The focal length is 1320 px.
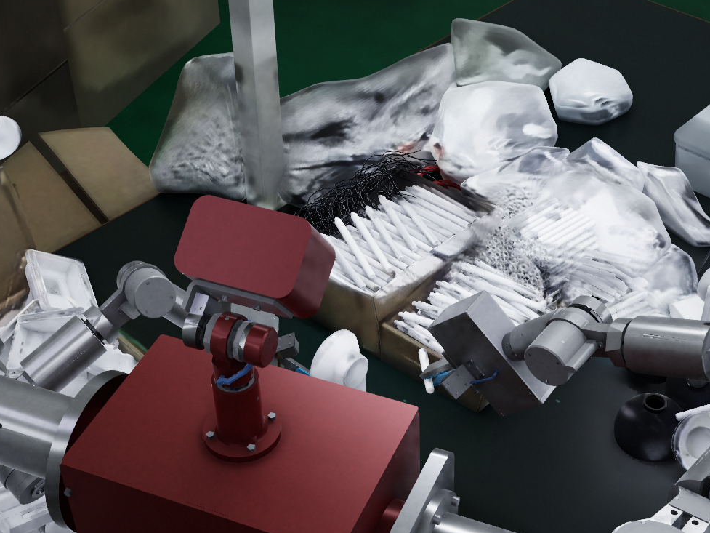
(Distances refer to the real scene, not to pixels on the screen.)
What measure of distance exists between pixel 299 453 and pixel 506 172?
1055 mm

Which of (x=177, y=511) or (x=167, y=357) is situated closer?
(x=177, y=511)

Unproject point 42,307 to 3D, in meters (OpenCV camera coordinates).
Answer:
(-0.467, 0.061, 1.968)

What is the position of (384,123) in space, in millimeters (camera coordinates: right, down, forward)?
(50, -245, 2269)

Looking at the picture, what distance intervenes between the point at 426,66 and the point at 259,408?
4.560ft

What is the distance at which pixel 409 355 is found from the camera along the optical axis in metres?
1.90

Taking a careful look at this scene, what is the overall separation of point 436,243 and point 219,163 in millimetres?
444

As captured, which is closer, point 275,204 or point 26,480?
point 26,480

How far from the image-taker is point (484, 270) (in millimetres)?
1970

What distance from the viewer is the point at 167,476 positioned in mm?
1107

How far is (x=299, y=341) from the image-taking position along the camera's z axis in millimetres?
1984

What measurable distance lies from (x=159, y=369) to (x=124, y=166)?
50.86 inches

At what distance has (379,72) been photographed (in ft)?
7.98

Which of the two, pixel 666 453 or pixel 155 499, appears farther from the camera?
pixel 666 453

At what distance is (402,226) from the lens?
2.00 meters

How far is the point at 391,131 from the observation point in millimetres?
2261

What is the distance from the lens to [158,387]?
1189mm

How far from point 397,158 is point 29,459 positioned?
1063 millimetres

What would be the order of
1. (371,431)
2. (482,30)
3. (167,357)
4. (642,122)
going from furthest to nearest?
(482,30) → (642,122) → (167,357) → (371,431)

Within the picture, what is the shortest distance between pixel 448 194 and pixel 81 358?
27.93 inches

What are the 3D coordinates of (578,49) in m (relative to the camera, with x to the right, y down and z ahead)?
(0.443, -0.430, 2.606)

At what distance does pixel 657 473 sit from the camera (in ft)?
5.76

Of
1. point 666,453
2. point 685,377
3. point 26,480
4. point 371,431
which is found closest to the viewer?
point 371,431
